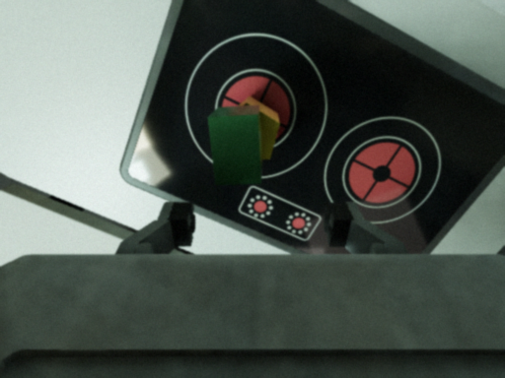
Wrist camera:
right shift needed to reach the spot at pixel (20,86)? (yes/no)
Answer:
no
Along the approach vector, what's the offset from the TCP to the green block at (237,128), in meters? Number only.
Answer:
0.019
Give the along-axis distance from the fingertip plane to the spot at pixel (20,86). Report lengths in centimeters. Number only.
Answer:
10.7
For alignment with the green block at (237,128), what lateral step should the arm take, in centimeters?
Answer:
left by 1.2
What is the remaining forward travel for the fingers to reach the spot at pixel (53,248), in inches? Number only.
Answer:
7.2
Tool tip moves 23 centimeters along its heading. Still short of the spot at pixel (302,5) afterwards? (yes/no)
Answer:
no
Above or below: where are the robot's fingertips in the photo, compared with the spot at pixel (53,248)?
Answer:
above
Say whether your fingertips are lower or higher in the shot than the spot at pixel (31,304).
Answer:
higher
